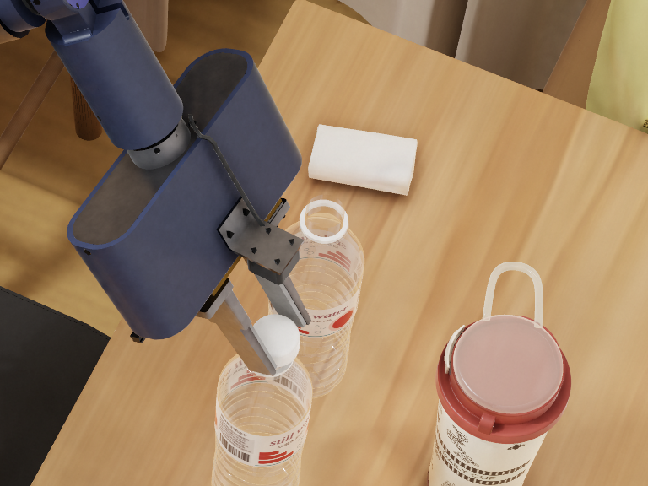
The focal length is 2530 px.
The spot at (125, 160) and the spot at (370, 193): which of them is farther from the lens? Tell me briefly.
The spot at (370, 193) is further.
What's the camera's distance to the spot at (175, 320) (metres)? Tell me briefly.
Roughly 1.47 metres.
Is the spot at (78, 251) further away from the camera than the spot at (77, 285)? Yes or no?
no
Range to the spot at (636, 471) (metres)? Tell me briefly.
Depth: 1.80 metres.
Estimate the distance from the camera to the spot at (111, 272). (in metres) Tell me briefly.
About 1.44 metres from the camera.
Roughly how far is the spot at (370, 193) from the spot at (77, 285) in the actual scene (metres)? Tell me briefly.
About 0.85 metres apart.
